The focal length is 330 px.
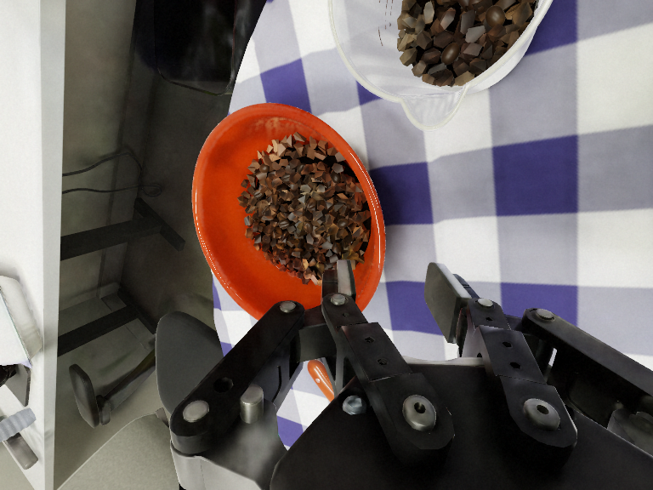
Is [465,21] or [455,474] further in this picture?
[465,21]

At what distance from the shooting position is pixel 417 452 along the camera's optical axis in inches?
2.50

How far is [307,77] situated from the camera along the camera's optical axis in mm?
246

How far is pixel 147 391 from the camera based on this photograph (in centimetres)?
173.2

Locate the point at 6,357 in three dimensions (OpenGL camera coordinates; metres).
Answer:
(-0.638, -0.225, -0.665)

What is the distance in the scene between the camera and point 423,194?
22.9 cm

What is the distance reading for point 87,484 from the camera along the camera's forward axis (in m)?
0.977

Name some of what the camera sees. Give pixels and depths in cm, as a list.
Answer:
- small dark brown chunks (292, 240): 27.1 cm
- desk chair (178, 363): 99.8 cm

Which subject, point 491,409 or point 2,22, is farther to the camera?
point 2,22

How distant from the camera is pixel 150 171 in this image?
1.557m

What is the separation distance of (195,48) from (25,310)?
0.710m

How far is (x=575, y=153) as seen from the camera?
181 millimetres

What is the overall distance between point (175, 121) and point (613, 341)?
5.031ft

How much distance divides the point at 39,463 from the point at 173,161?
117.4 cm

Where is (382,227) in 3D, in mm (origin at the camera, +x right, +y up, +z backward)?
(32, 10, -190)

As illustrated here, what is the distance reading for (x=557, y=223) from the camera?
195mm

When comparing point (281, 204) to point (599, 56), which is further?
point (281, 204)

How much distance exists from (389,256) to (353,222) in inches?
1.68
